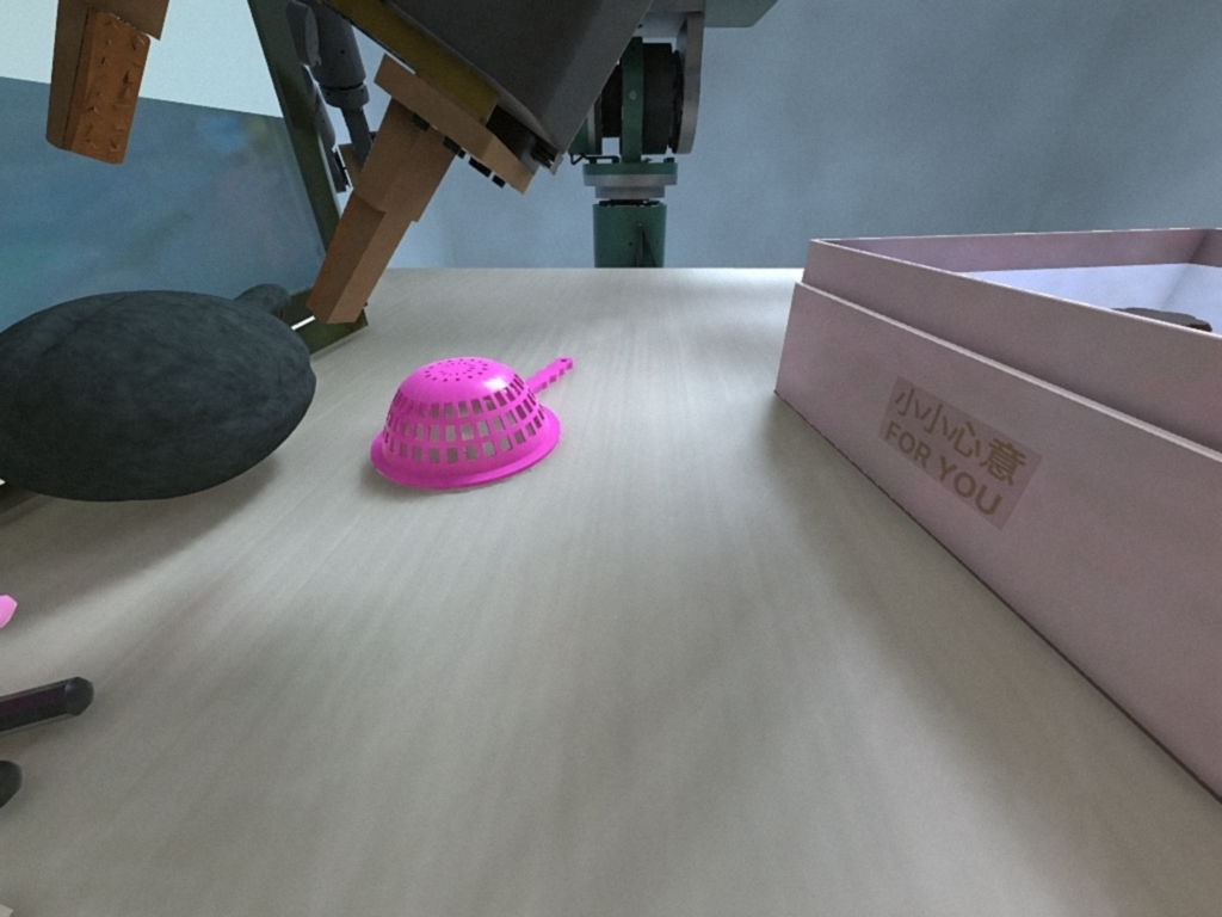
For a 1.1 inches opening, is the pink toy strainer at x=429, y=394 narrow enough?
nope
